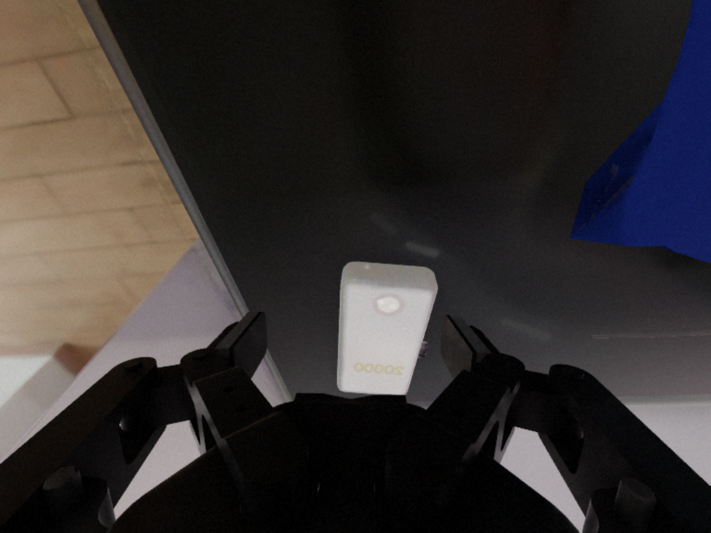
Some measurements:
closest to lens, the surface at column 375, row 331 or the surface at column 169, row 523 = the surface at column 169, row 523
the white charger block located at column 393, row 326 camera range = 0.239m
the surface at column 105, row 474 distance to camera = 0.072m
